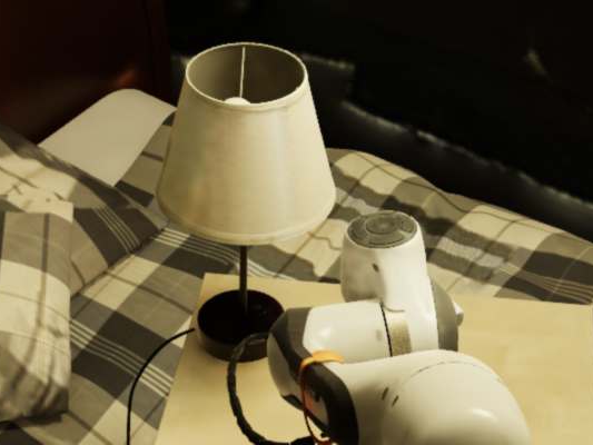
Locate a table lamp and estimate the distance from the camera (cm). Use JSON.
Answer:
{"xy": [225, 175], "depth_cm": 169.2}

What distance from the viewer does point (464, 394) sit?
1067 millimetres

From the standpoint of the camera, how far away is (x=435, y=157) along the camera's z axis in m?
3.537

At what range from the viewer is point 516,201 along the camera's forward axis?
3.452m

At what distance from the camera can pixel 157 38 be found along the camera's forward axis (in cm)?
328.9

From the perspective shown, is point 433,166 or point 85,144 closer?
point 85,144

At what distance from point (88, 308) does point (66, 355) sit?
8.51 inches

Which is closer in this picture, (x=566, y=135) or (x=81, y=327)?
(x=81, y=327)

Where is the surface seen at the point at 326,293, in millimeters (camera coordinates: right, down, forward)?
(42, 100, 2031)

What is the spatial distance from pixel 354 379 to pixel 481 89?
7.443 feet

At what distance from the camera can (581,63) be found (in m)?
3.428

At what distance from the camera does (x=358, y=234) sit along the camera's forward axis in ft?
4.588

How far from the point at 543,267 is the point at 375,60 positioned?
999 mm

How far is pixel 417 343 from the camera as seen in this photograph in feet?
4.429

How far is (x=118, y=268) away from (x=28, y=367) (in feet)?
1.298

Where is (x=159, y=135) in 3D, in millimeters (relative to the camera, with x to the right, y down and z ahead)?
(-279, -178, 2938)

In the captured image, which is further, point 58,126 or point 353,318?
point 58,126

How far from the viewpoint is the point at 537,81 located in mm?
3352
